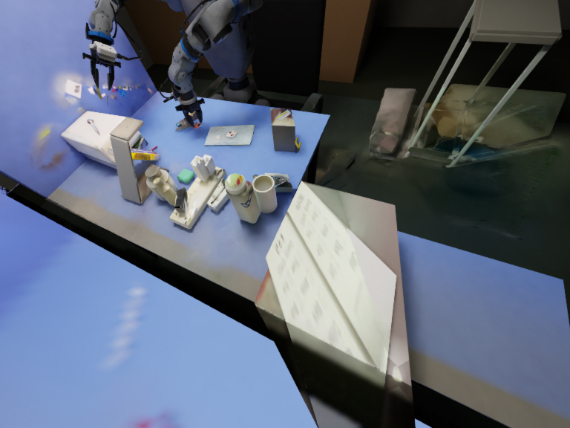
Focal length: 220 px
> So how far away from us is the small box @ (287,139) in this picture (centimeters)? Leave out the unit.
69.3
> Find the distance between the stand @ (133,189) and the light grey sheet @ (246,134). (Unit: centimeters) Leave out the unit.
42.3
> Let me know the depth of the stand @ (133,189). (Unit: centimeters) Leave out the unit.
62.9
> distance camera the large carton @ (310,319)
(Unit: centimeters) Leave out the unit.
38.4
> For the long cream-white block @ (200,195) and the spot at pixel (378,91), whose distance to the camera is larger?
spot at pixel (378,91)
> I need the actual distance from the long cream-white block @ (200,195) to the spot at pixel (330,40), not the on-screen one. (Unit: centimeters) Leave out the unit.
196.6
> When you look at this photo, can you tell me which of the two, the spot at pixel (335,222) or the light grey sheet @ (246,134), is positioned farther away from the camera that took it?
light grey sheet @ (246,134)
